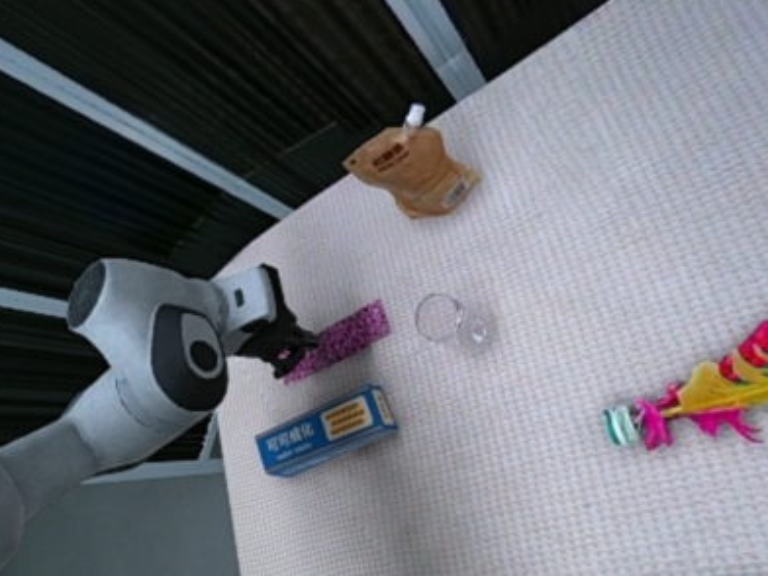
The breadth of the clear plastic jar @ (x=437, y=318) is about 2.1 inches.
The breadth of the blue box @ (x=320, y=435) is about 2.9 inches.
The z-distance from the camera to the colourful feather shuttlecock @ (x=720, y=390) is 17.5 inches.
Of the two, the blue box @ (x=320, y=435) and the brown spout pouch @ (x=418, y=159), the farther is the blue box.
